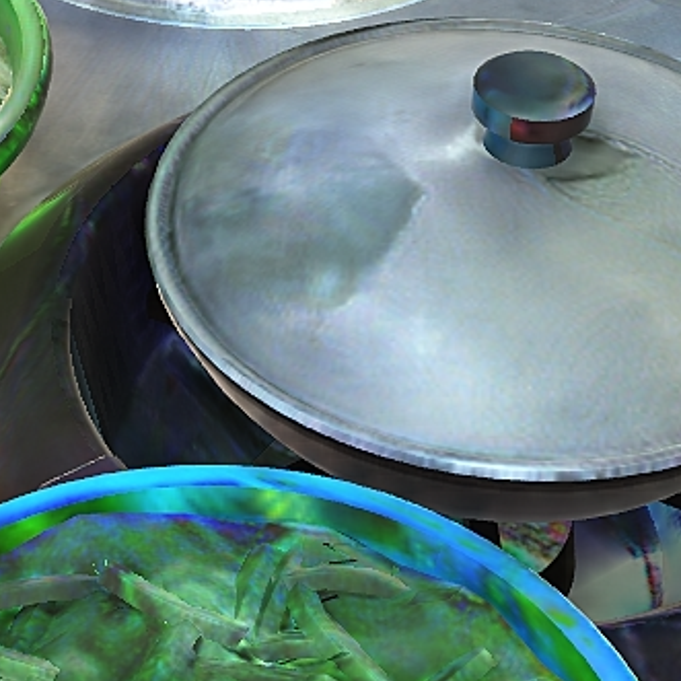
Check: the metal pot lid located at (x=482, y=334) nearer than 10 inches to camera?
A. No
B. Yes
A
Depth of the spot at pixel (x=470, y=194) from the viewer?
A. 11.6 inches
B. 24.0 inches
B
How much farther from the viewer is the spot at pixel (x=134, y=56) than the spot at pixel (x=455, y=217)?
A. 72.8 inches
B. 39.5 inches
C. 21.4 inches
D. 11.6 inches
D
For the spot at pixel (x=675, y=315) and the spot at pixel (x=112, y=25), which is farther from the camera?
A. the spot at pixel (x=675, y=315)
B. the spot at pixel (x=112, y=25)
B
Is the spot at pixel (x=243, y=657) more in the foreground than the spot at pixel (x=223, y=289)?
A. No
B. Yes
B
